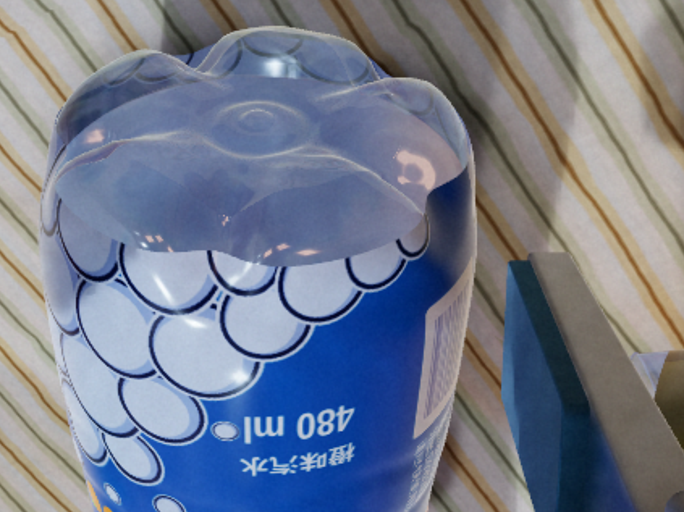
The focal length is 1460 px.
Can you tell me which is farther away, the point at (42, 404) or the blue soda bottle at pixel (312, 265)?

The point at (42, 404)

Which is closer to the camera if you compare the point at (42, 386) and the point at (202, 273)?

The point at (202, 273)

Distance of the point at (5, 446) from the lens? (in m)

0.320 meters

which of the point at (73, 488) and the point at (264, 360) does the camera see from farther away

The point at (73, 488)

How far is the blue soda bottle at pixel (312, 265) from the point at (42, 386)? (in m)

0.131 meters

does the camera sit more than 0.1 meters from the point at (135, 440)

Yes

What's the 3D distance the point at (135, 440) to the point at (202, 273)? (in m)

0.034 meters

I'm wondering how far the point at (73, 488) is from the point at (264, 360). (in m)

0.140 meters

